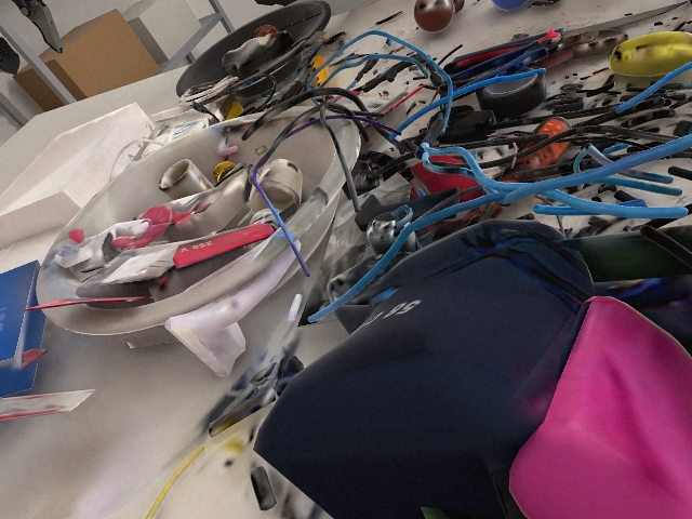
The distance separating the red packaging at <181, 257> and the spot at <37, 64> is roughly 175 cm.
The distance separating the spot at <683, 57> and the spot at <500, 487> is roughly 35 cm.
The distance separating the spot at <173, 231> and the spot at <68, 40> is roughly 191 cm.
